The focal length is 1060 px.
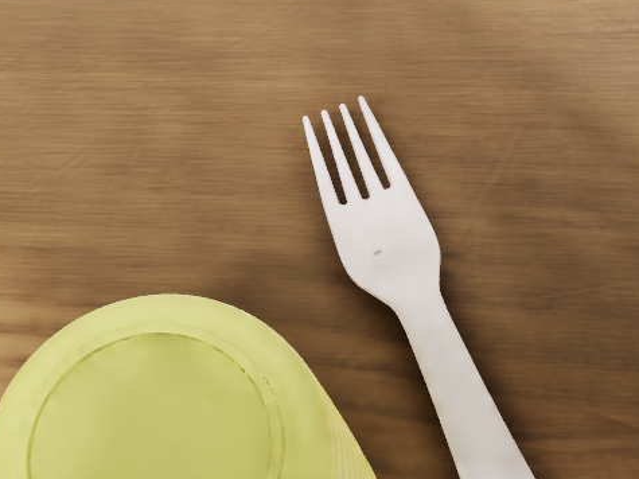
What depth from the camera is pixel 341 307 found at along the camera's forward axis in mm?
266

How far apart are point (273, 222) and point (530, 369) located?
0.076 m

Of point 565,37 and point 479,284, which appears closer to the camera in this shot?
point 479,284

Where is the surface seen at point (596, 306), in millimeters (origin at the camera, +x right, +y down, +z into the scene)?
(69, 17, 263)

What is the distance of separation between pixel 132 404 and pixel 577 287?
13.5 cm

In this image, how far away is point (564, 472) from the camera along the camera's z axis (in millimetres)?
245

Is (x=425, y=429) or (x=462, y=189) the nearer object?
(x=425, y=429)

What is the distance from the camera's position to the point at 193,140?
29.0 centimetres

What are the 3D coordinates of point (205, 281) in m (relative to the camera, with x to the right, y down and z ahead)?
(-0.029, 0.011, 0.271)

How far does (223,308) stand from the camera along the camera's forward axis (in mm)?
178

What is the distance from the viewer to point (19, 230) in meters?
0.280

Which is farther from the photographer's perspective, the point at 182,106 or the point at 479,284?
the point at 182,106

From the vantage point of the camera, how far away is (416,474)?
0.247 metres

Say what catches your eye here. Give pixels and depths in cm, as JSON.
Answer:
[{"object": "yellow cup", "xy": [246, 478], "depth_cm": 16.3}]

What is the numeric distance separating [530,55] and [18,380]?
179 millimetres

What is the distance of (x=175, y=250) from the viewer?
27.5cm

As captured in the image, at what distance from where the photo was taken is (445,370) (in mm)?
245

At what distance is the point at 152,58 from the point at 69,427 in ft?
0.514
